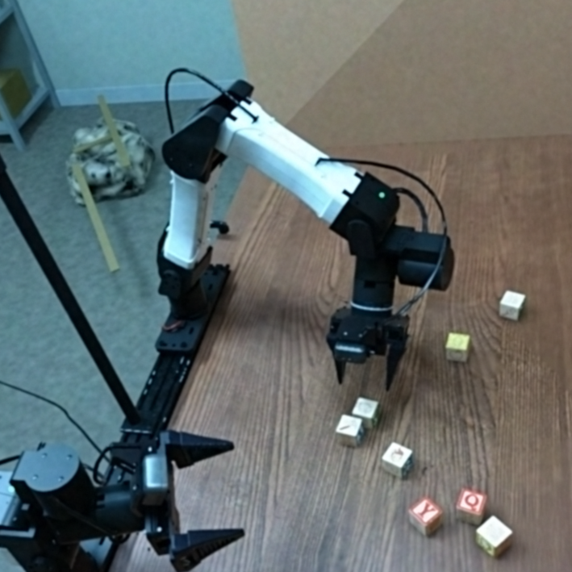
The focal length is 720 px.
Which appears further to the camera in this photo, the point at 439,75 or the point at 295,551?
the point at 439,75

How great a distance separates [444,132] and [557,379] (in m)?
0.683

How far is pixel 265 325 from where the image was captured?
48.86 inches

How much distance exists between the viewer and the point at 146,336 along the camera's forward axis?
235.8cm

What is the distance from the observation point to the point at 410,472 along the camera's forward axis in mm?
978

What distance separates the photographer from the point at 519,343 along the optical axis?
3.662 feet

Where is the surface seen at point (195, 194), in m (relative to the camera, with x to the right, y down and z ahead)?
(-0.127, -0.129, 1.013)

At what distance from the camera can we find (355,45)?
4.750ft

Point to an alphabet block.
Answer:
[467, 504]

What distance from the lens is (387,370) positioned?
3.214 feet

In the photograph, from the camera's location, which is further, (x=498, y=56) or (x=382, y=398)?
(x=498, y=56)

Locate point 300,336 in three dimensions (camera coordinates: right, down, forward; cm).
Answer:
(2.4, 8.6, 120.6)

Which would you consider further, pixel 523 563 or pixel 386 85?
pixel 386 85

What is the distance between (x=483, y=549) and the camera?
2.888 feet

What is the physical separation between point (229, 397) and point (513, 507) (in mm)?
455

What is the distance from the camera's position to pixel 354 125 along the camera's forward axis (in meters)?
1.577

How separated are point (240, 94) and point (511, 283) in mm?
580

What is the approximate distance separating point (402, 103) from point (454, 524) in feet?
3.011
